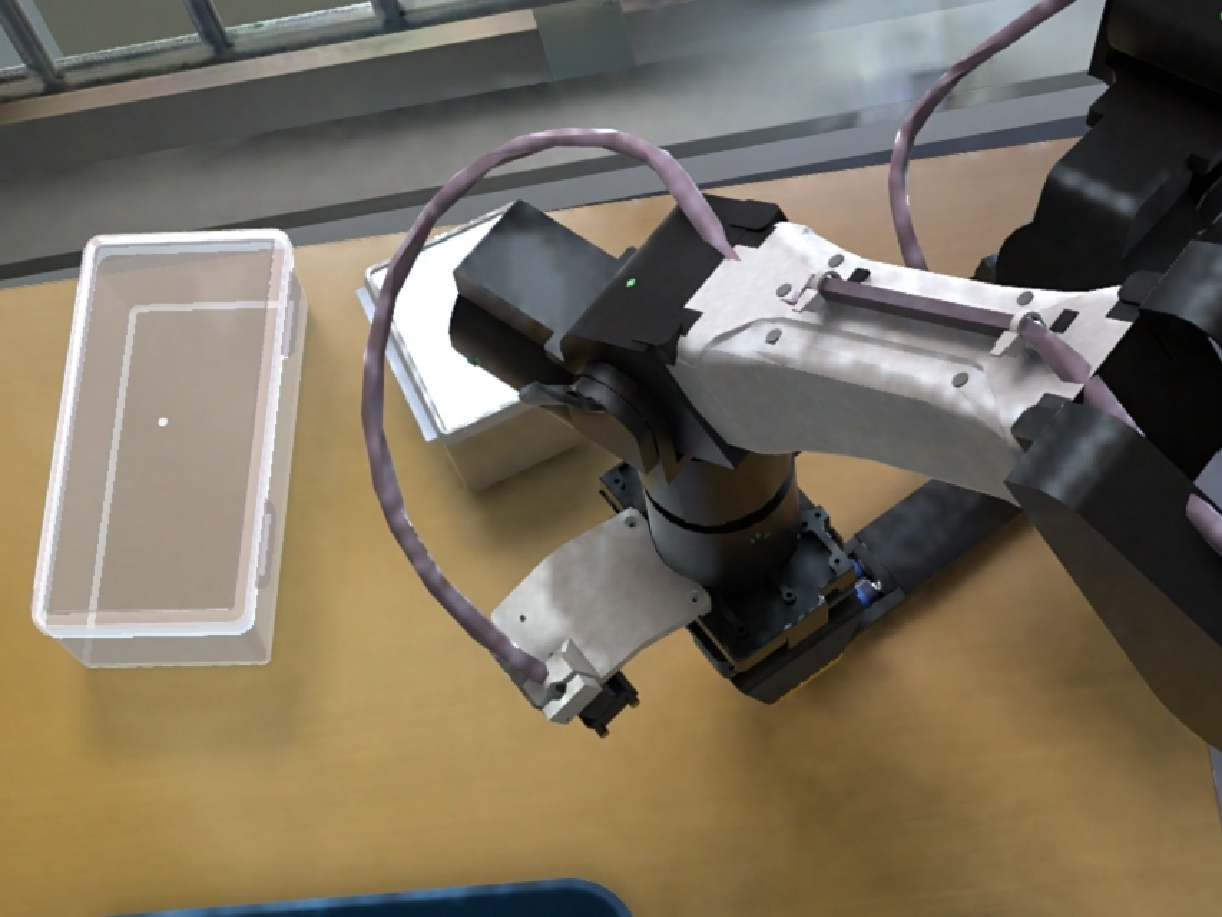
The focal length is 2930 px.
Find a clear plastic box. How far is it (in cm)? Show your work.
Location: (146, 450)
Edges: (147, 666), (193, 232)
Apparent span = sqrt((193 - 147)^2 + (666 - 232)^2) = 436 px
True span: about 19.4 cm
Depth = focal length * true span / apparent span = 2930 * 19.4 / 436 = 130.4 cm
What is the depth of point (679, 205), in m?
0.968
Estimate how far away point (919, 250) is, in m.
1.088
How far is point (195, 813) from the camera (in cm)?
122.9
